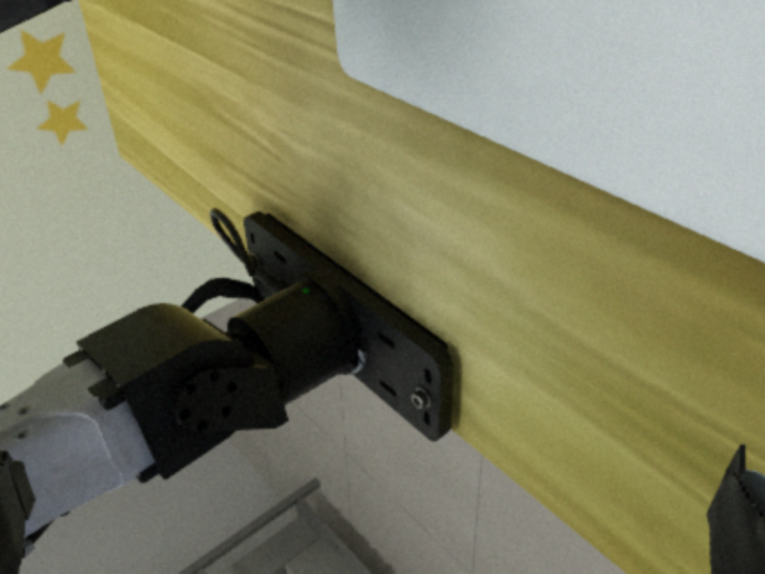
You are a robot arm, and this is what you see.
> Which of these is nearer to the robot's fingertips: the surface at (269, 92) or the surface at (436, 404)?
Closer one's the surface at (436, 404).
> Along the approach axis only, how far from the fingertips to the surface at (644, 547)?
14.7 cm along the approach axis.
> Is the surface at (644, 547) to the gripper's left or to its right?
Right!
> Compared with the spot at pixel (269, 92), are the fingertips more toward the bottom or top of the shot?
The fingertips are closer to the bottom edge than the spot at pixel (269, 92).
